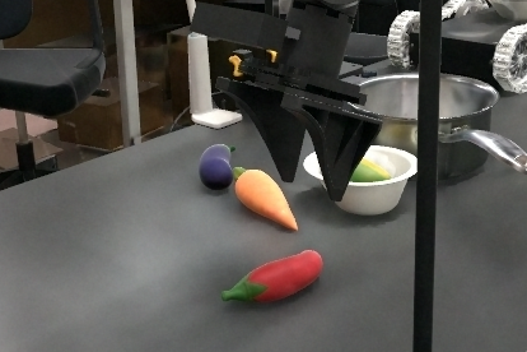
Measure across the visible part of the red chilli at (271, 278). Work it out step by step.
Real span ≈ 3.2 cm
Edge pixels: (266, 264), (278, 299)
Span in the image = sqrt((278 - 266)^2 + (299 - 264)^2) = 37 px
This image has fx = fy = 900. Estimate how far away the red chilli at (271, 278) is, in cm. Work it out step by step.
Depth = focal length * real span / span in the image = 900 * 3.2 / 37 = 77.8 cm
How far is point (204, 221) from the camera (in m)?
0.96
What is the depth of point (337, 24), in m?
0.75
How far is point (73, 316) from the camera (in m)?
0.79
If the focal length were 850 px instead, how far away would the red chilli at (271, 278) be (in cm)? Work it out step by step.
Depth = focal length * real span / span in the image = 850 * 3.2 / 37 = 73.5 cm
